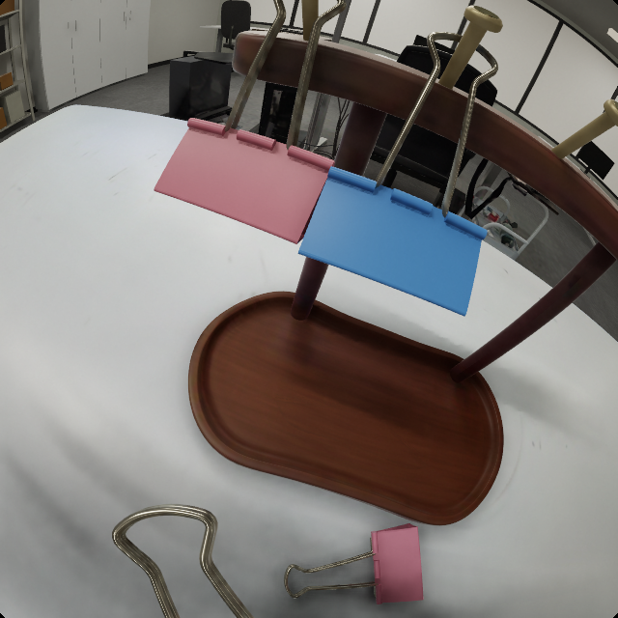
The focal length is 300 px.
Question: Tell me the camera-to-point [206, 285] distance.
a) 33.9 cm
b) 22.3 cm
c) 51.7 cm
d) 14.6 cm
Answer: b) 22.3 cm

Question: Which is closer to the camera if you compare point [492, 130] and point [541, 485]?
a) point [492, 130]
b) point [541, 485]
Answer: a) point [492, 130]

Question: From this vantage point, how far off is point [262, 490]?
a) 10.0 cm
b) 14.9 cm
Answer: b) 14.9 cm

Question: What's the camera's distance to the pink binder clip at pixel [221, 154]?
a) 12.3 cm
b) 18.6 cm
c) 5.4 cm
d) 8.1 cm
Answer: d) 8.1 cm

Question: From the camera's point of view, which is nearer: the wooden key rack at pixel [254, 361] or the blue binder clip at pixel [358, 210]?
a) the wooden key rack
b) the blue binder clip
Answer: b) the blue binder clip

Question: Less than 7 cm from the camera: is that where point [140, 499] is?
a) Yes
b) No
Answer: b) No

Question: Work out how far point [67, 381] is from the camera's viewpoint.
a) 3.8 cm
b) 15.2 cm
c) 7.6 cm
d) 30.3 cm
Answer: b) 15.2 cm

